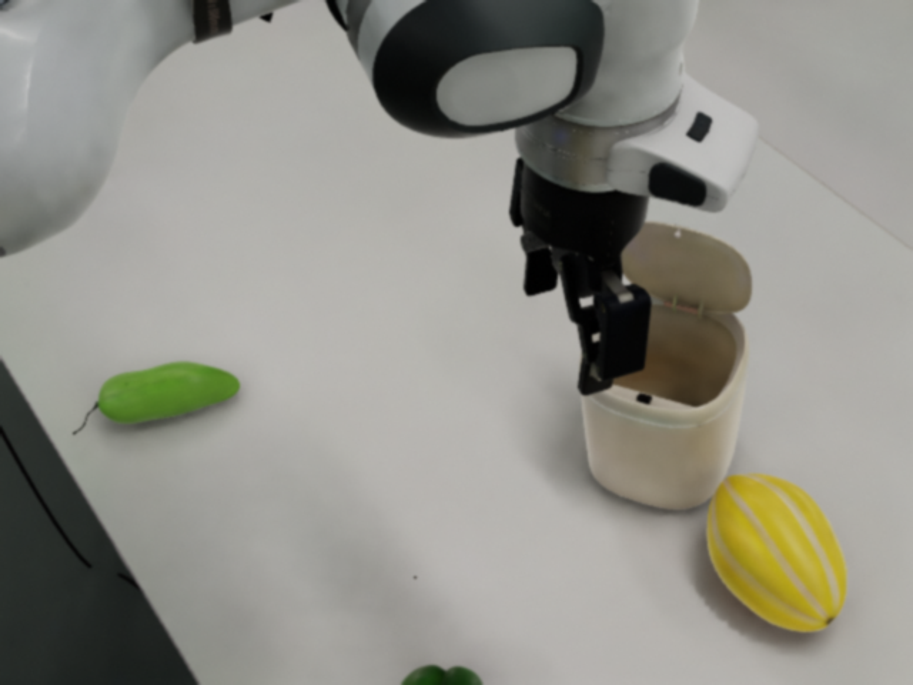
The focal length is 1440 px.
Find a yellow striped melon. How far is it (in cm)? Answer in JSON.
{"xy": [768, 564], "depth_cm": 110.8}
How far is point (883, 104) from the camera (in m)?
1.58
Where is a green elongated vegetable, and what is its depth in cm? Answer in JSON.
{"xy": [173, 398], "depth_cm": 133.2}
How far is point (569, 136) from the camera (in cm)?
76.0
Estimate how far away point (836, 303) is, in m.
1.39
